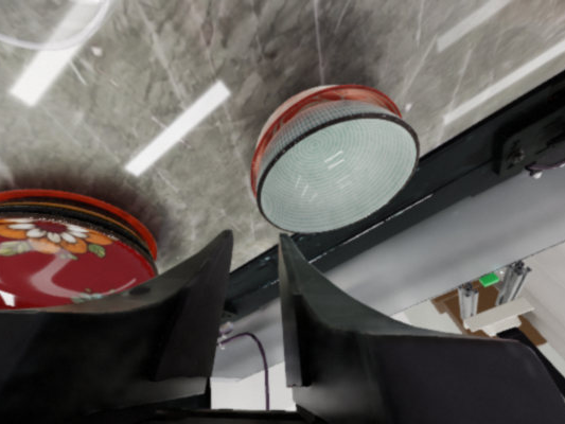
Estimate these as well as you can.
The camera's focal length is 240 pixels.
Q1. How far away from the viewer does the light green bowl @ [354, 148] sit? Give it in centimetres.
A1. approximately 19.7 cm

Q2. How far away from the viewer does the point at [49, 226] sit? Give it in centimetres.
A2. approximately 16.7 cm

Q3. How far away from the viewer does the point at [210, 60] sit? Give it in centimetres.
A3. approximately 15.8 cm

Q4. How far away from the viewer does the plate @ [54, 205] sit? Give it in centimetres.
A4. approximately 16.2 cm

